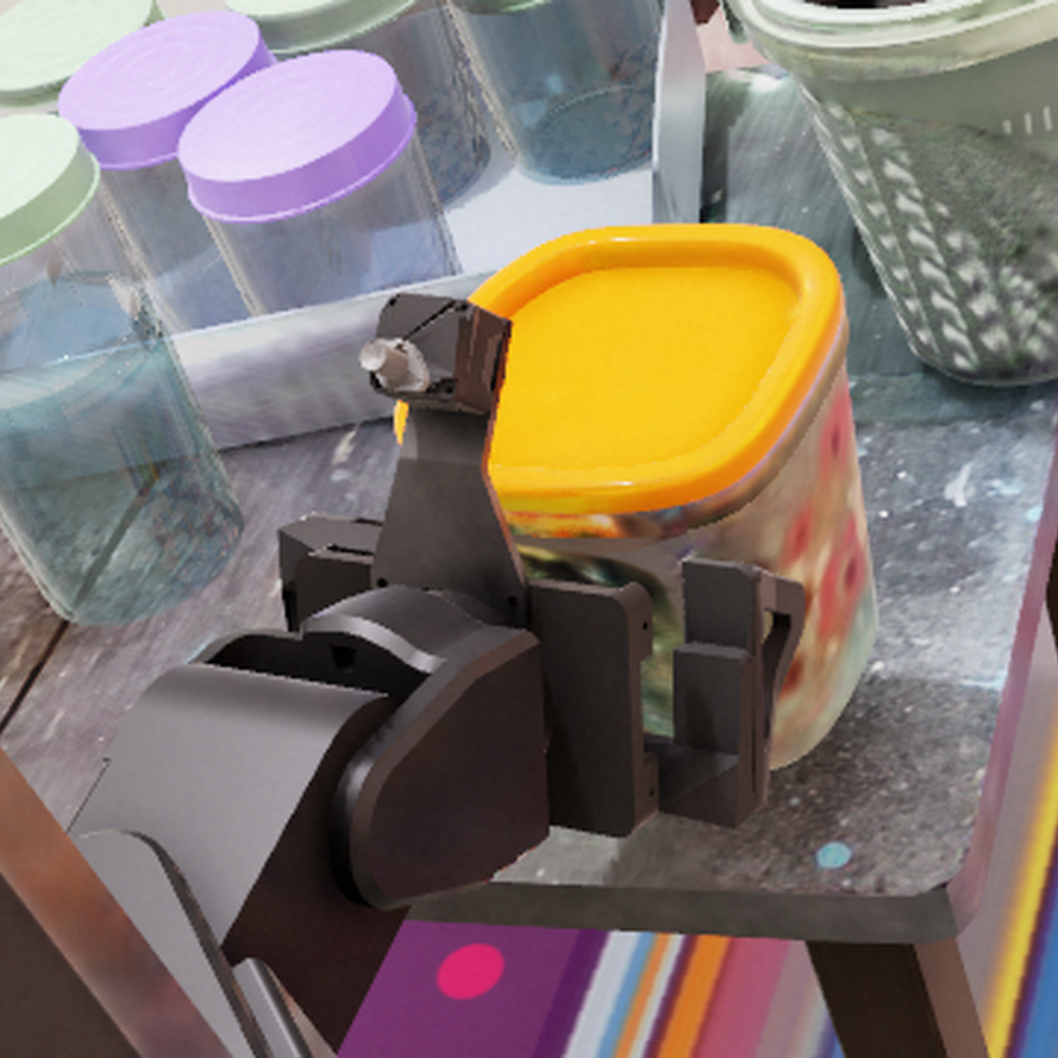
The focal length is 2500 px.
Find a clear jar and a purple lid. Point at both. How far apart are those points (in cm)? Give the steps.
Clear jar: pixel (274, 277), depth ≈ 99.7 cm
Purple lid: pixel (310, 121), depth ≈ 98.5 cm
Difference across the image ≈ 6.2 cm
Depth difference = 99.7 - 98.5 = 1.2 cm
Total distance = √(difference across the image² + depth difference²) = √(6.2² + 1.2²) = 6.3 cm
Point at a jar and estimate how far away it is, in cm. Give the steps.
Location: (45, 374)
Edge pixels: (12, 291), (170, 608)
Apparent size = √((170 - 12)² + (608 - 291)²) = 354 px
True size ≈ 14.0 cm
Depth = focal length · true size / apparent size = 2500 · 14.0 / 354 = 98.9 cm
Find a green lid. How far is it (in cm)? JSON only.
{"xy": [7, 166], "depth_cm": 103.3}
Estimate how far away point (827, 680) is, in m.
0.733
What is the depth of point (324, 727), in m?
0.560
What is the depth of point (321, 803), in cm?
55.5
